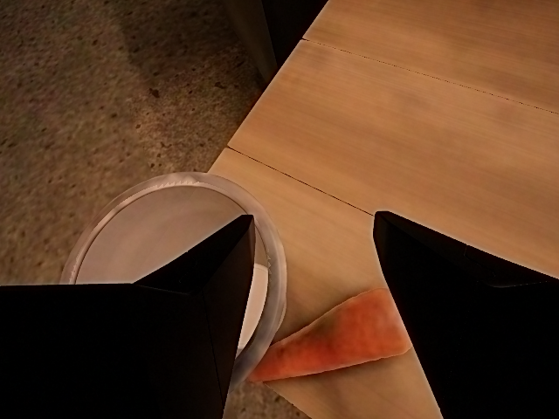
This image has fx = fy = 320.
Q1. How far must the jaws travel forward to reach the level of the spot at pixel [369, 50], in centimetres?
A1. About 25.4 cm.

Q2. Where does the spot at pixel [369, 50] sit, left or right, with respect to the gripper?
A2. Right.

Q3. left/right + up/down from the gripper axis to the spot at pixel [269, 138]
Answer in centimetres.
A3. Left: 2.5 cm and down: 1.4 cm.

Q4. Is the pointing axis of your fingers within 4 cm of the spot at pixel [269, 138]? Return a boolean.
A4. True

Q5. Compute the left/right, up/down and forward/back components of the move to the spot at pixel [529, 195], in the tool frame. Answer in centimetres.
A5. Right: 17.4 cm, down: 3.9 cm and forward: 12.3 cm.

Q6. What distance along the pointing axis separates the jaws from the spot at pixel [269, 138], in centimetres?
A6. About 20.0 cm.

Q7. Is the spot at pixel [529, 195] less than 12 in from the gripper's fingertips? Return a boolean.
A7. True

